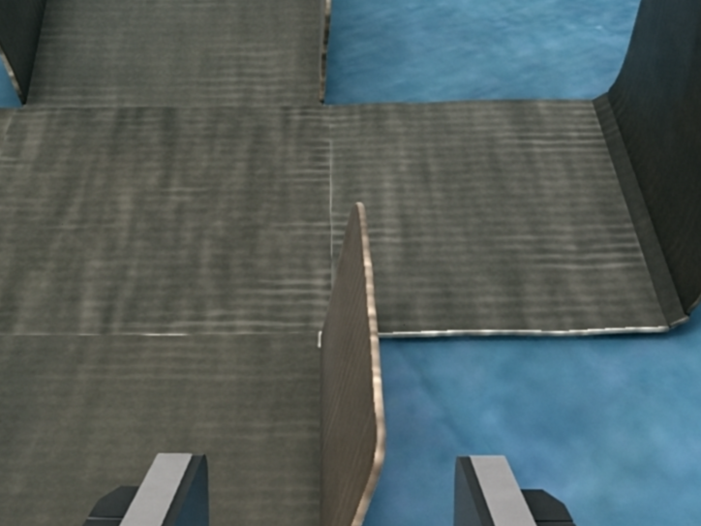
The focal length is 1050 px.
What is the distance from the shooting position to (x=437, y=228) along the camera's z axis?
0.30 meters

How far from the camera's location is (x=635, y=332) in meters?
0.27

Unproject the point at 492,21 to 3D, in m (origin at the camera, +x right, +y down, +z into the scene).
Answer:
(0.052, -0.088, 0.383)

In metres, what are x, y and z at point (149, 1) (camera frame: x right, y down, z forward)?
(-0.071, -0.092, 0.366)

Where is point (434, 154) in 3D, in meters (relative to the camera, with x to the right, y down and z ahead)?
(0.025, -0.033, 0.319)

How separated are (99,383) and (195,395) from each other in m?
0.02

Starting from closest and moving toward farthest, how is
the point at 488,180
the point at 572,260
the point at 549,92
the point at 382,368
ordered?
1. the point at 382,368
2. the point at 572,260
3. the point at 488,180
4. the point at 549,92

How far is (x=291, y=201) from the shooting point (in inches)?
11.99

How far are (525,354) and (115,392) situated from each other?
0.10 metres

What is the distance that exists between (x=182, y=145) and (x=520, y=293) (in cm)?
11.5

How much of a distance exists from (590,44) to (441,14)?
0.180 feet

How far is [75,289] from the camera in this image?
0.911ft

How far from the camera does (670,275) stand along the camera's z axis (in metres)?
0.28

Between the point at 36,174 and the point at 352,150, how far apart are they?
0.10 meters

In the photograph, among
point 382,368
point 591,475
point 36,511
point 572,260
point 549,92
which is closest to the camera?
point 36,511

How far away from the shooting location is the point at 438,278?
0.28 meters

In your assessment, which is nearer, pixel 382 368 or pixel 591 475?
pixel 591 475

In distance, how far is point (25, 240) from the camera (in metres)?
0.29

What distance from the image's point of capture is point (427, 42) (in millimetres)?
373

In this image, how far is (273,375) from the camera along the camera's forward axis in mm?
254

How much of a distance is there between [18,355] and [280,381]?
0.216 ft

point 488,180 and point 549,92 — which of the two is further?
point 549,92
